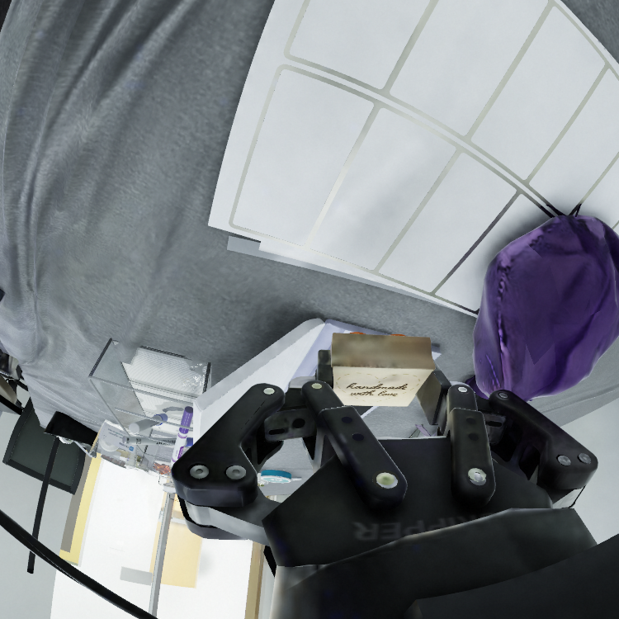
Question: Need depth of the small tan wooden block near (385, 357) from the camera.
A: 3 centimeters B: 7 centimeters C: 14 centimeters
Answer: C

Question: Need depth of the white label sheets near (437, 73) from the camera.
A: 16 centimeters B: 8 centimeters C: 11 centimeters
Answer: C

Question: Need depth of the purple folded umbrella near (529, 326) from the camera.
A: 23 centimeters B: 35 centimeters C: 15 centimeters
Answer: C

